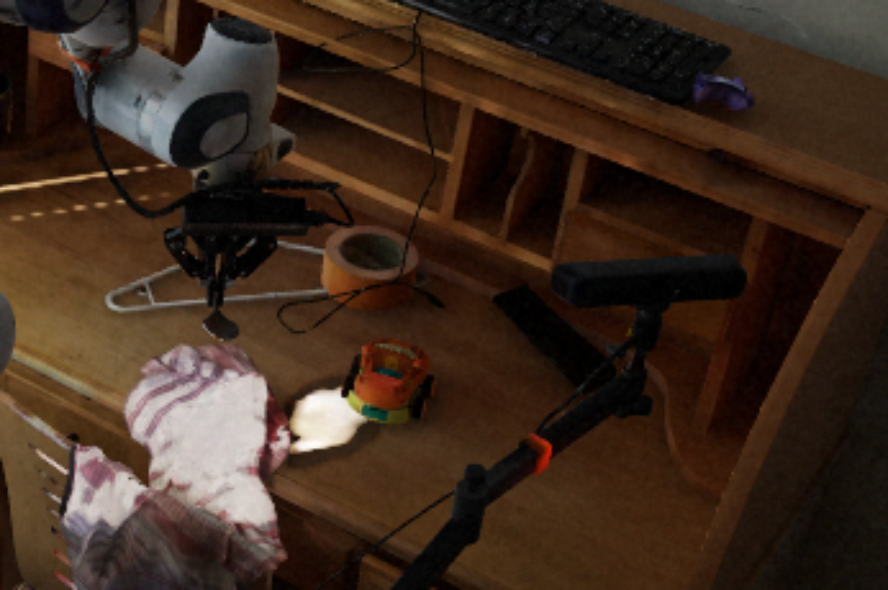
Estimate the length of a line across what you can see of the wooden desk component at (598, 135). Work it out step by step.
Actual span ≈ 49.1 cm
Edges: (424, 70), (854, 231)
Span in the image = √((854 - 424)² + (231 - 70)²) = 459 px
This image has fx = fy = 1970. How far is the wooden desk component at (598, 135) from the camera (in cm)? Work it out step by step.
Distance from the camera = focal length × actual span / span in the image = 1970 × 49.1 / 459 = 210.7 cm
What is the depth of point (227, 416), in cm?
219.8
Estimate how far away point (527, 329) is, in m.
2.391
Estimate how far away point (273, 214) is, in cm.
208.8
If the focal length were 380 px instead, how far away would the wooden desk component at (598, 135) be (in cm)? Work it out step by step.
Distance from the camera = focal length × actual span / span in the image = 380 × 49.1 / 459 = 40.6 cm
